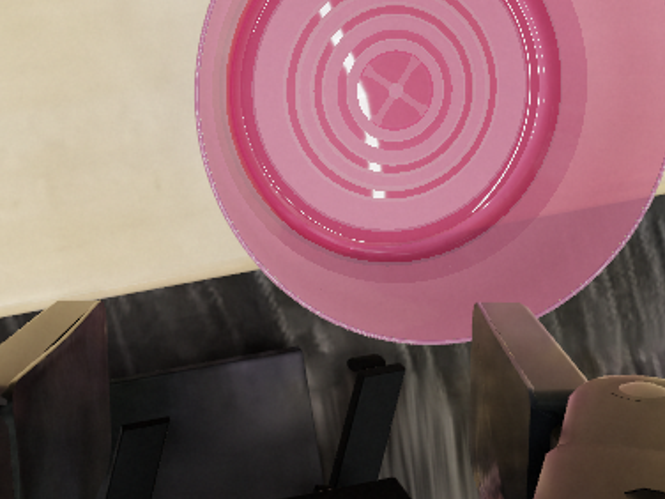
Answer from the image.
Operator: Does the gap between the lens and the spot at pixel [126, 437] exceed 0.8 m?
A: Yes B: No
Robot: A: Yes
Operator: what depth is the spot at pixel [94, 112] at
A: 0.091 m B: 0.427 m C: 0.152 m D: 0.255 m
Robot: D: 0.255 m
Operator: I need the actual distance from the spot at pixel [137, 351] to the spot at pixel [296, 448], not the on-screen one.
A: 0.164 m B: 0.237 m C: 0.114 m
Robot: B: 0.237 m
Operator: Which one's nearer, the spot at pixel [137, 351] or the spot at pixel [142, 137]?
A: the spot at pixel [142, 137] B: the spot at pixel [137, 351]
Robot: A: the spot at pixel [142, 137]
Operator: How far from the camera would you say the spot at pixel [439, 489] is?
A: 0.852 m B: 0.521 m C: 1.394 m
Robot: C: 1.394 m
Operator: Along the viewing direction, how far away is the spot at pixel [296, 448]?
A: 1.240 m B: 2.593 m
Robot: A: 1.240 m
